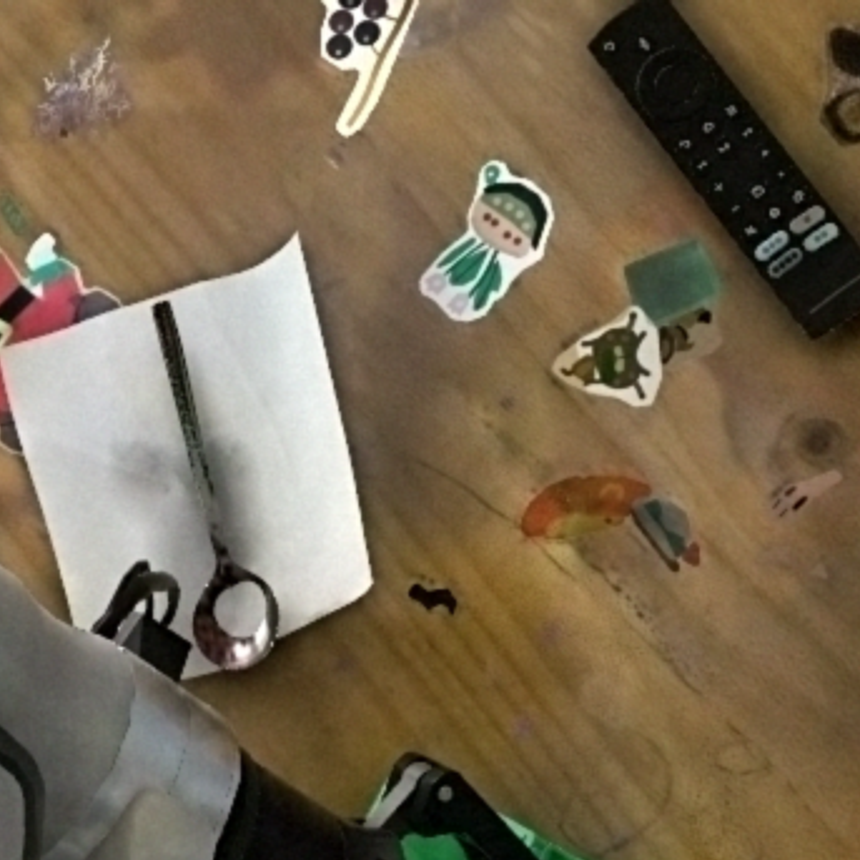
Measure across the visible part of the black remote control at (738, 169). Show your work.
Physical size ≈ 15.7 cm
Edges: (617, 12), (852, 315)
Apparent size = sqrt((852 - 617)^2 + (315 - 12)^2) = 383 px
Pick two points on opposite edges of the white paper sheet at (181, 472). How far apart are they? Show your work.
Physical size ≈ 12.9 cm
Edges: (42, 513), (343, 426)
Apparent size = sqrt((343 - 42)^2 + (513 - 426)^2) = 313 px
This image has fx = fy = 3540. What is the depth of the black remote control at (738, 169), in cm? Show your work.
Distance from the camera = focal length * physical size / apparent size = 3540 * 15.7 / 383 = 145.1 cm
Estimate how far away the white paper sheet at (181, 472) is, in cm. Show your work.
Distance from the camera = focal length * physical size / apparent size = 3540 * 12.9 / 313 = 145.9 cm
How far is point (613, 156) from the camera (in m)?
1.403
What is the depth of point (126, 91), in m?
1.450
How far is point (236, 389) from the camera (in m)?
1.406
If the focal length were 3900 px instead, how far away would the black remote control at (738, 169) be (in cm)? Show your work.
Distance from the camera = focal length * physical size / apparent size = 3900 * 15.7 / 383 = 159.9 cm
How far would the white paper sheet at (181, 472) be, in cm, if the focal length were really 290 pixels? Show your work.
Distance from the camera = focal length * physical size / apparent size = 290 * 12.9 / 313 = 12.0 cm
